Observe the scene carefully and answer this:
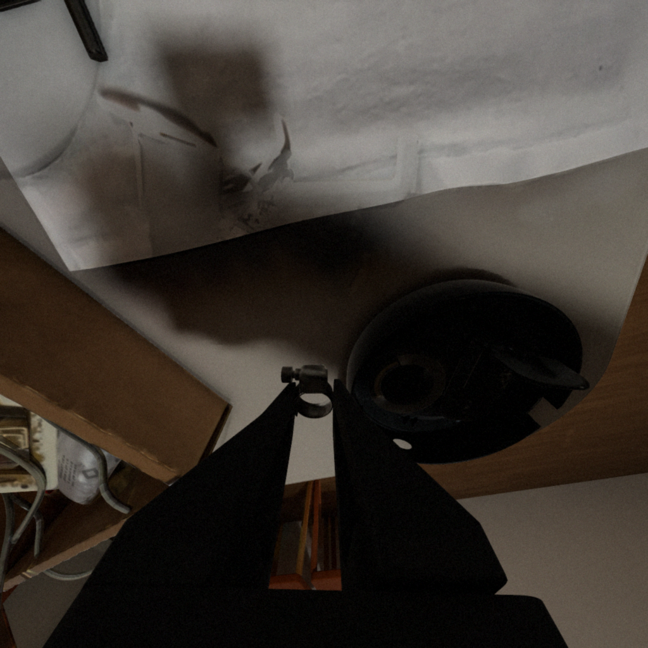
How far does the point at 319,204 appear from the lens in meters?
0.125

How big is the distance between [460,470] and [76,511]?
6.107ft

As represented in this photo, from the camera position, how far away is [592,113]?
0.355 ft

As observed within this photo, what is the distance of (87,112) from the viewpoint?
0.353 feet

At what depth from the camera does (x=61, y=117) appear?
10.8 cm

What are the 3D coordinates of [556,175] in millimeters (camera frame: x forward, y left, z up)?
(120, -128, 81)

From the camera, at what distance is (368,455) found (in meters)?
0.054

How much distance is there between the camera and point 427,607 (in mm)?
31

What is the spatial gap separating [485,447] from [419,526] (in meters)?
0.200

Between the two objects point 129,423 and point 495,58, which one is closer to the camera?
point 495,58

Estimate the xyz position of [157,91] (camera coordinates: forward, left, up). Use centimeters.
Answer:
(10.4, 7.9, 11.1)

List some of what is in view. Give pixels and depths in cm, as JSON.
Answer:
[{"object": "cable", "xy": [21, 501], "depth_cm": 19.8}, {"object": "metal hose clamp", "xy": [307, 384], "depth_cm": 9.8}]

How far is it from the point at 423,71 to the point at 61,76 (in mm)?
168

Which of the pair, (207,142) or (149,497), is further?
(149,497)

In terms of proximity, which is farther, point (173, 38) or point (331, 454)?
point (331, 454)

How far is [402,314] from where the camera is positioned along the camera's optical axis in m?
0.129

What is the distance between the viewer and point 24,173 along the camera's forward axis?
0.388 ft

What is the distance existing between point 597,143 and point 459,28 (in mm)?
92
